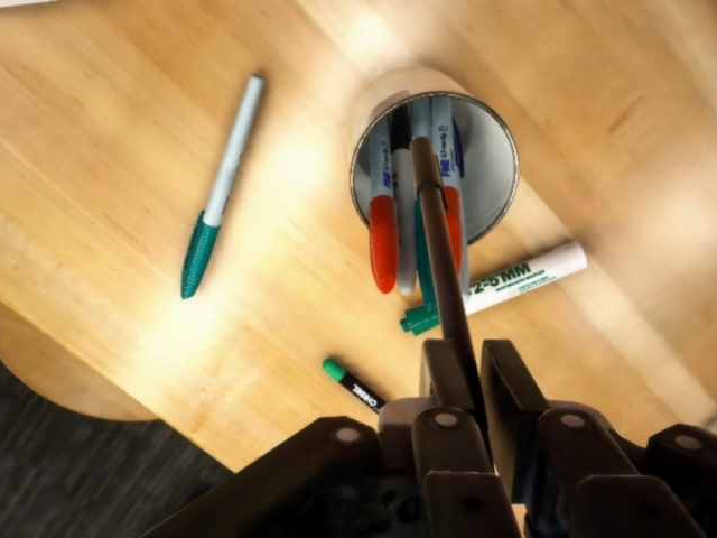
I need to know which of point (x=160, y=10) and the green marker @ (x=356, y=390) is farther from the camera.

The green marker @ (x=356, y=390), I'd say.

Of point (x=346, y=290) and the white orange-red pen @ (x=381, y=169), which one is farther from the camera?

Point (x=346, y=290) is farther.

Does the white green pen @ (x=230, y=152) fall at a range of less than 60 cm from the camera? Answer yes or no.

yes

